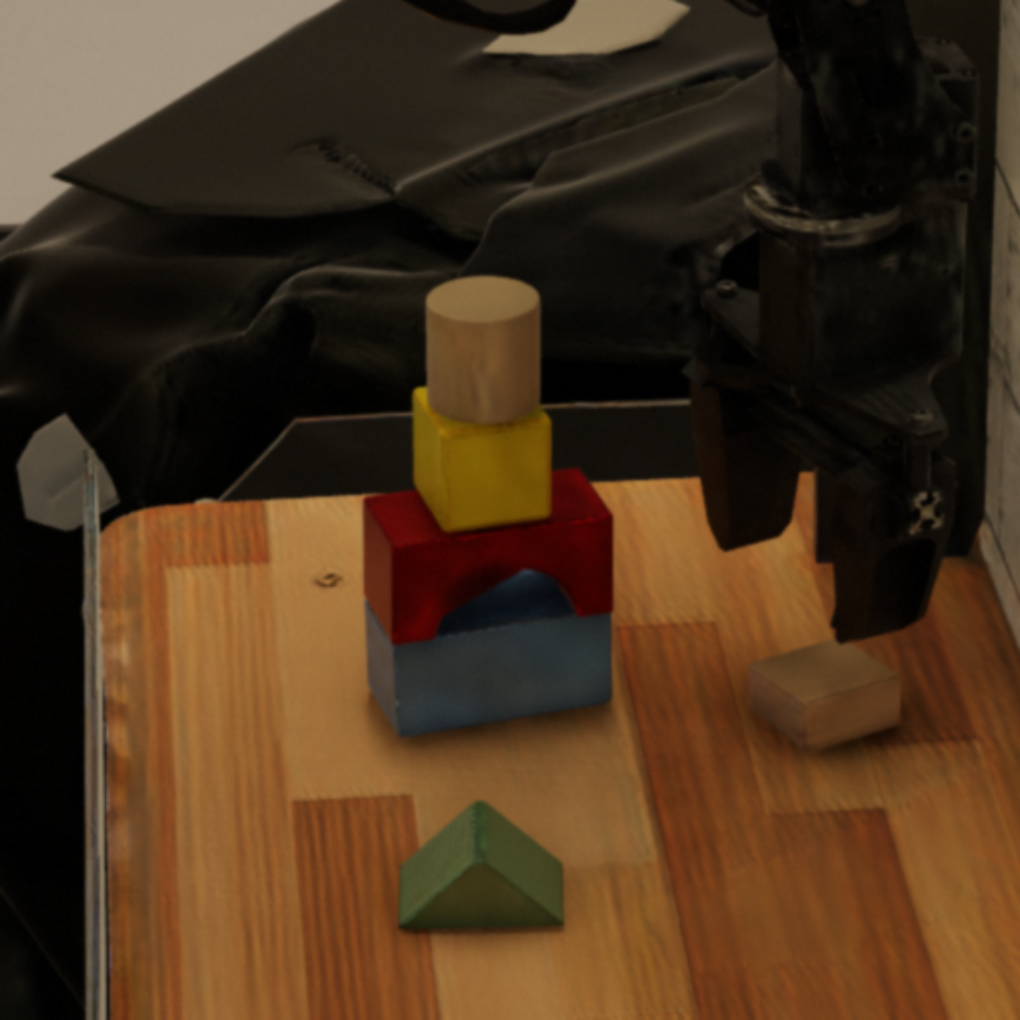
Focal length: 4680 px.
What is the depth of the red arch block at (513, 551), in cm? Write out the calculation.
True span ≈ 6.6 cm
Endpoints: (364, 573), (612, 538)
Span in the image = √((612 - 364)² + (573 - 538)²) = 250 px
Distance = focal length × true span / span in the image = 4680 × 6.6 / 250 = 123.6 cm
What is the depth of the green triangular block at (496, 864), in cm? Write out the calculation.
True span ≈ 4.0 cm
Endpoints: (402, 864), (563, 864)
Span in the image = 563 - 402 = 161 px
Distance = focal length × true span / span in the image = 4680 × 4.0 / 161 = 116.3 cm
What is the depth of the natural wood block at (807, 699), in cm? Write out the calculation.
True span ≈ 3.9 cm
Endpoints: (756, 714), (896, 674)
Span in the image = √((896 - 756)² + (714 - 674)²) = 146 px
Distance = focal length × true span / span in the image = 4680 × 3.9 / 146 = 125.0 cm
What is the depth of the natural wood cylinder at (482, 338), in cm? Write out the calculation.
True span ≈ 4.0 cm
Endpoints: (482, 275), (482, 423)
Span in the image = 423 - 275 = 148 px
Distance = focal length × true span / span in the image = 4680 × 4.0 / 148 = 126.5 cm
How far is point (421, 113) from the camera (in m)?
1.603
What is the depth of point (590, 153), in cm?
154.8
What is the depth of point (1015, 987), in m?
1.113
